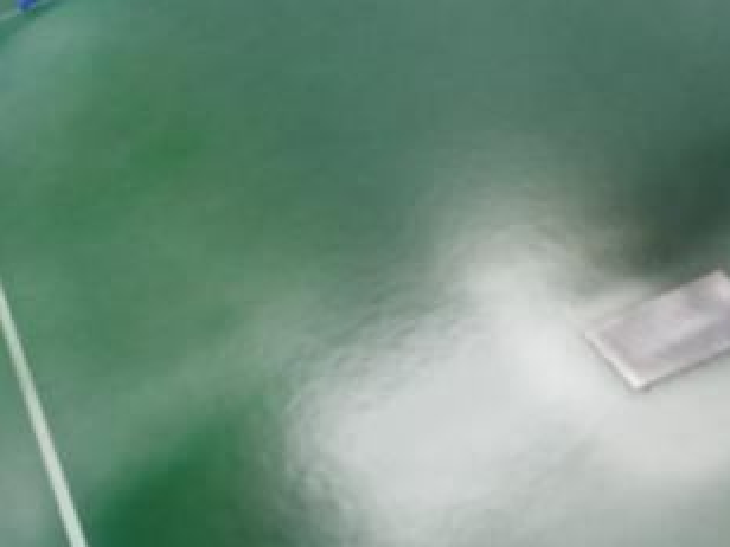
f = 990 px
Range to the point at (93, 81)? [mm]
780 mm
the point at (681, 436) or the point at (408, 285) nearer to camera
The point at (681, 436)
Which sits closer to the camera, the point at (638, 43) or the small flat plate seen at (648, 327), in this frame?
The small flat plate seen at (648, 327)
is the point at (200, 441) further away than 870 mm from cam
No
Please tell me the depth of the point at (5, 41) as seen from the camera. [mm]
876 mm
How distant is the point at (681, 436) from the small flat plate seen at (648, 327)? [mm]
63 mm
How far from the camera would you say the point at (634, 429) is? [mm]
416 mm
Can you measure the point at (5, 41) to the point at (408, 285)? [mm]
531 mm
